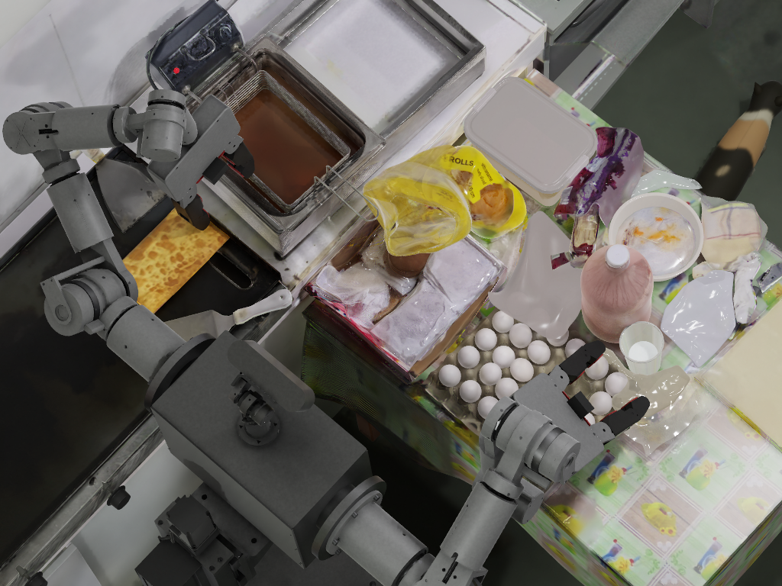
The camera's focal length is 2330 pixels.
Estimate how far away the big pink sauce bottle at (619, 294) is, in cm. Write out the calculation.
Real span ≈ 12.8 cm
Opposite edges: (581, 294), (651, 294)
Apparent span = 651 - 581 = 70 px
Depth = focal length · real span / apparent span = 2330 · 12.8 / 70 = 426.1 cm
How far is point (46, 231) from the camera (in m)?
4.33
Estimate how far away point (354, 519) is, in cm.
376.5
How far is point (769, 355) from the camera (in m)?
4.39
